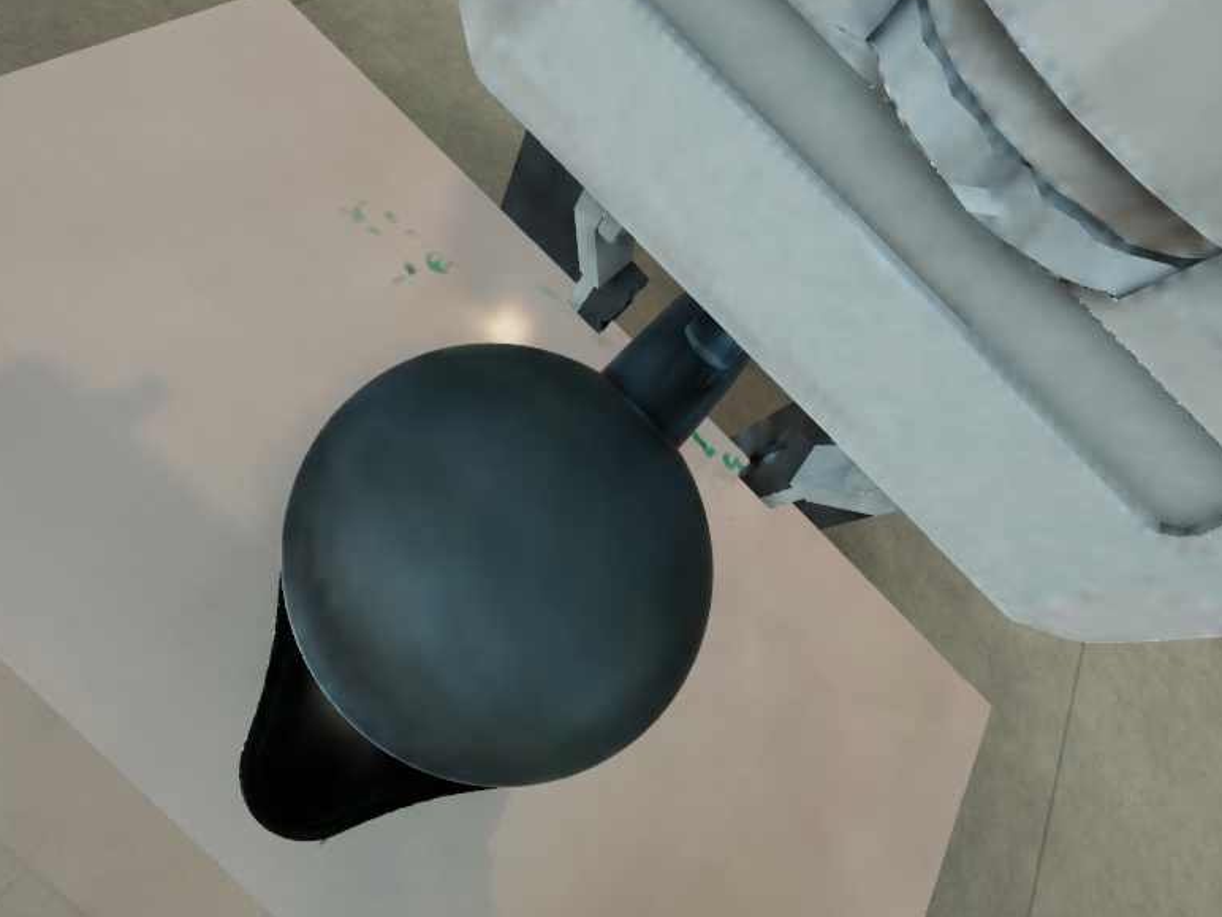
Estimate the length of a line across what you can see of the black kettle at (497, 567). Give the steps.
Physical span ≈ 10.5 cm
Edges: (283, 528), (710, 606)
Apparent span = √((710 - 283)² + (606 - 528)²) = 434 px
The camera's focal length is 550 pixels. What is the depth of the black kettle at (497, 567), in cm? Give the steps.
Distance from the camera = focal length · physical span / apparent span = 550 · 10.5 / 434 = 13.3 cm
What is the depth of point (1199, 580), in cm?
9.9
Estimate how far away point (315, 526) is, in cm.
12.2
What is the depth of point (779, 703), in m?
0.381
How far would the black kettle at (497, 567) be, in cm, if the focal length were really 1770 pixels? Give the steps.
Distance from the camera = focal length · physical span / apparent span = 1770 · 10.5 / 434 = 42.8 cm
